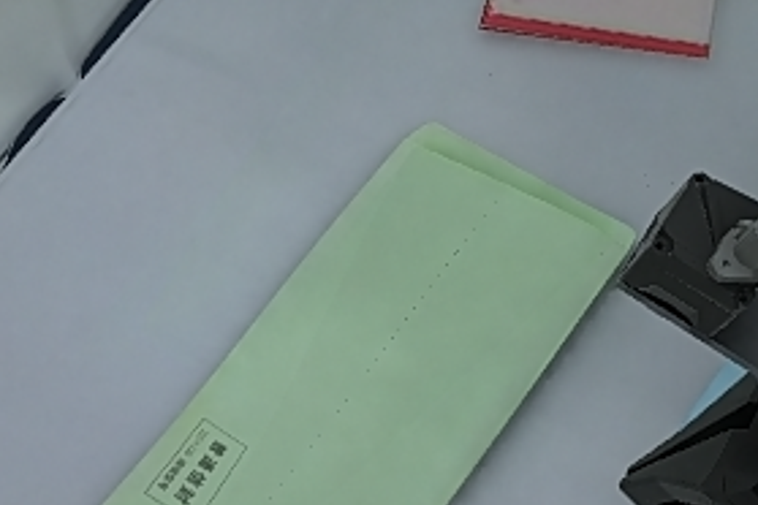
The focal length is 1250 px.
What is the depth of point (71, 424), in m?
0.512
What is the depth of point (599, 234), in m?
0.514
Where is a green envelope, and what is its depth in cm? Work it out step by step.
Location: (408, 362)
Endpoints: (266, 308), (475, 465)
Size in the image = sqrt((475 - 266)^2 + (465 - 308)^2) = 261 px
Real size ≈ 10.9 cm
Distance from the camera = focal length * real size / size in the image = 1250 * 10.9 / 261 = 52.2 cm
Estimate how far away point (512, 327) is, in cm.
49.5
